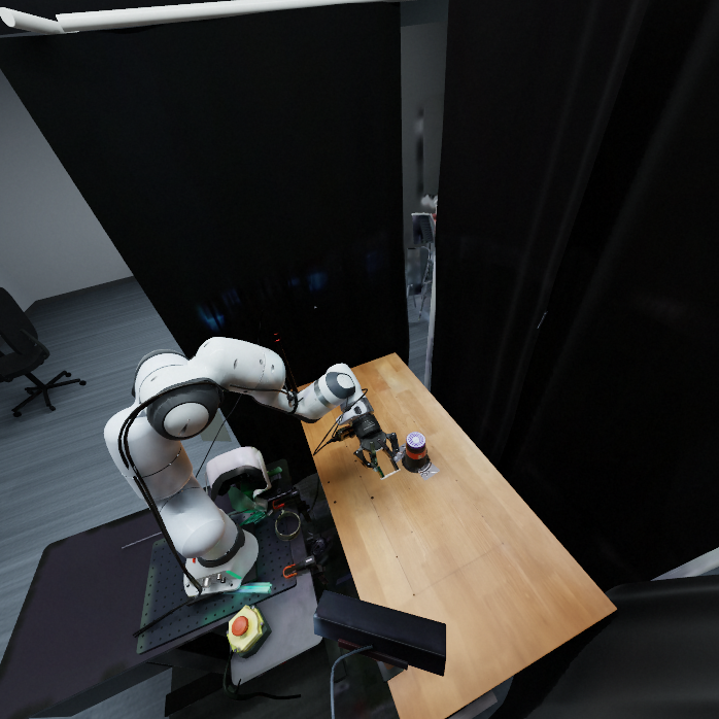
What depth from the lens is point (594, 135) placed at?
67.0 centimetres

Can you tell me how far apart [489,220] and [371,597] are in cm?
122.2

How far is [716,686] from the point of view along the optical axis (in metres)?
0.381

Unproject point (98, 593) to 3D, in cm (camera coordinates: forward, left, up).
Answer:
(88.5, 83.3, -74.8)

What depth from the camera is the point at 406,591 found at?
2.652ft

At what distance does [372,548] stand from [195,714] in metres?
1.275

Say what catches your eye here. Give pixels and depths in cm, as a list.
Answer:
- black holder [419,464]: 106.6 cm
- stop button [246,641]: 71.8 cm

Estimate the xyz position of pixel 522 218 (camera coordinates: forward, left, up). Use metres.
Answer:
(0.943, -0.492, 0.423)

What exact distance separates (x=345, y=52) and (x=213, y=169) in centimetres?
51.9

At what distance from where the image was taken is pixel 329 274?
127.5cm

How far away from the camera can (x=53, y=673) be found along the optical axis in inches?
29.46

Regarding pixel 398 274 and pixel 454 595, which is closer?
pixel 454 595

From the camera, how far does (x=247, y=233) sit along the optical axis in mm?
1069

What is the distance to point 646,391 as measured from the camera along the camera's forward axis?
0.781m

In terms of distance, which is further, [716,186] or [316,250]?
[316,250]

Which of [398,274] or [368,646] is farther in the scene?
[398,274]

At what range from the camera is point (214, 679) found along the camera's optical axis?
1224 mm

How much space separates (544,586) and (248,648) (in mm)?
796
